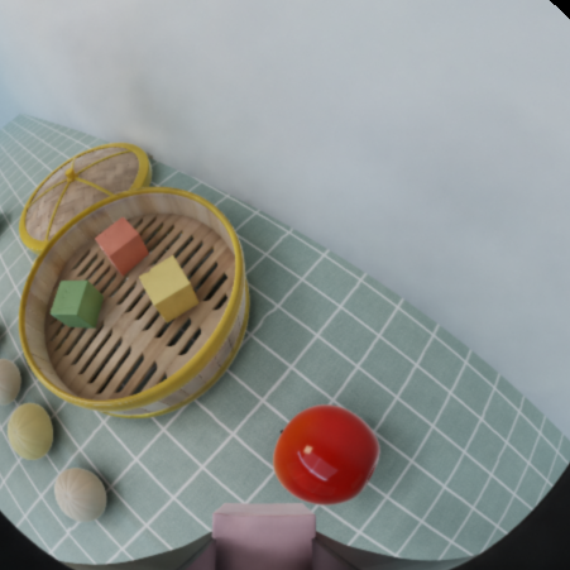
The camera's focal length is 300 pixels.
**Question:** fingertips to the bamboo steamer basket at pixel (71,253) under 50cm?
**Answer:** Yes.

**Question:** Say whether the arm needs to shift left or right to align with the yellow bun at pixel (29,424).
**Answer:** left

**Question:** What distance is the yellow cube at pixel (172,301) from the camera at in centimetres? Digits only.
**Answer:** 23.1

**Question:** how far till the fingertips are even with the yellow bun at pixel (29,424)
I need it in centimetres. Digits only.
**Answer:** 10.8

**Question:** Looking down the gripper's axis, how far ahead of the tips is the red apple at pixel (330,451) in centimetres? Digits only.
**Answer:** 6.7

**Question:** What about the green cube at pixel (76,309), within 14cm of the jaw tips?
**Answer:** No.

